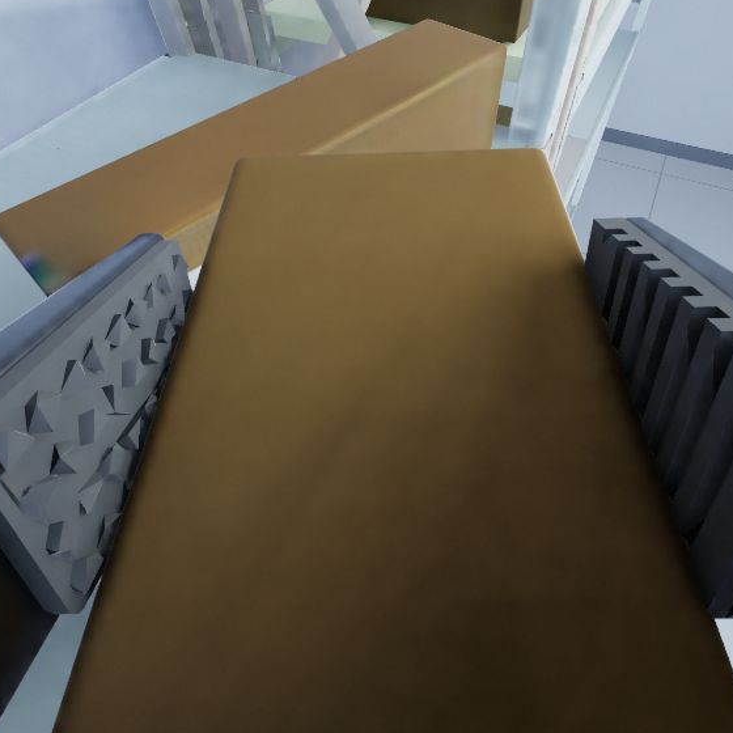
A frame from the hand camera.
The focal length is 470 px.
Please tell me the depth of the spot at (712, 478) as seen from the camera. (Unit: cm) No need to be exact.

4 cm

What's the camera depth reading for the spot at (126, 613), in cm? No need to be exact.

5 cm

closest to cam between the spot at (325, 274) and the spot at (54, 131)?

the spot at (325, 274)

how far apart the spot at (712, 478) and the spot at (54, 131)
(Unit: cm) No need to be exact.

51 cm

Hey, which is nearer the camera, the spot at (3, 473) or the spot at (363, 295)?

the spot at (3, 473)

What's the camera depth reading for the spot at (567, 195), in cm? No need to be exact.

100 cm

